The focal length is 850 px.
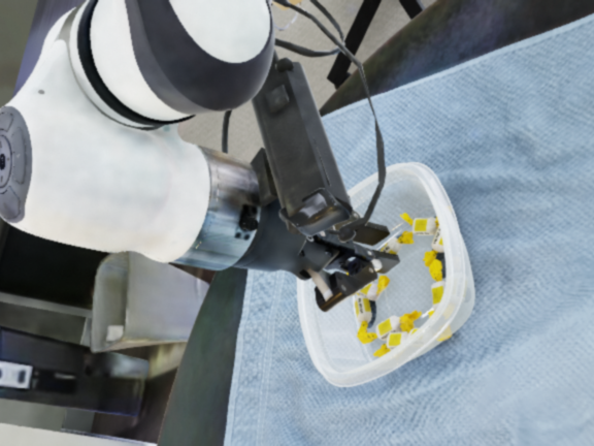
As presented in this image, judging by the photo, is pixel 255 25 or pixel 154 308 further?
pixel 154 308

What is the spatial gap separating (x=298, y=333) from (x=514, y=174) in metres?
0.28

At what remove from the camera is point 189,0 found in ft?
1.60

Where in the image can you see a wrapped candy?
(404, 239)

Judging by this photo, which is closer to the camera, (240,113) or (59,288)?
(59,288)

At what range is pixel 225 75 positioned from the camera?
503mm

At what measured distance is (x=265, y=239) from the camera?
0.62 m

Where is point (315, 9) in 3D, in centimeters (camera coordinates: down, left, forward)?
(-60.5, -5.1, 242.6)

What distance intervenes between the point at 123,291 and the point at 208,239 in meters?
1.88

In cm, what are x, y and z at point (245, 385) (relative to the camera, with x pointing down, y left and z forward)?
(16.9, 5.3, 89.0)

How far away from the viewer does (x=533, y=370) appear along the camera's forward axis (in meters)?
0.63

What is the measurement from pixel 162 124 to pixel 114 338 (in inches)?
69.86

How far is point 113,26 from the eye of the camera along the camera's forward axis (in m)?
0.51

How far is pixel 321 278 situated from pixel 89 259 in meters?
1.86

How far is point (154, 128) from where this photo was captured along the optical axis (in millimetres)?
591

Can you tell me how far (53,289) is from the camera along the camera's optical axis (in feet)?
7.71

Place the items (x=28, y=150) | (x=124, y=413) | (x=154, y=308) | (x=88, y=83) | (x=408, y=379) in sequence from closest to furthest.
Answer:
(x=28, y=150)
(x=88, y=83)
(x=408, y=379)
(x=154, y=308)
(x=124, y=413)

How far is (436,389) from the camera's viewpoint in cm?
68.8
